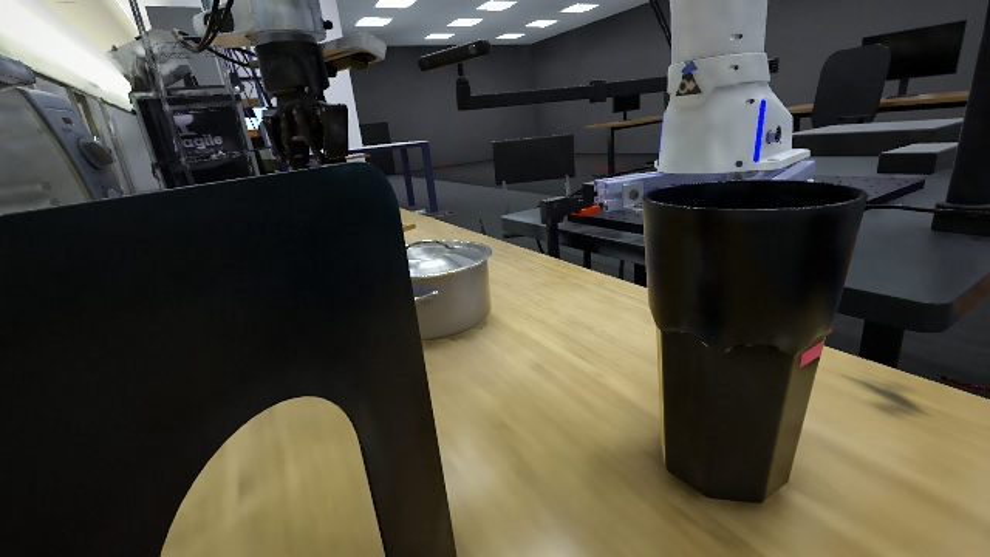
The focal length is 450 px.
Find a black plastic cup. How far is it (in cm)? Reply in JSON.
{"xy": [715, 304], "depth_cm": 16.4}
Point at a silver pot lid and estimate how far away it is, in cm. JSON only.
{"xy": [471, 252], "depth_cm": 41.1}
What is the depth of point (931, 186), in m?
0.699
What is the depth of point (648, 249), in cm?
18.7
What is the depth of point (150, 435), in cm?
6.8
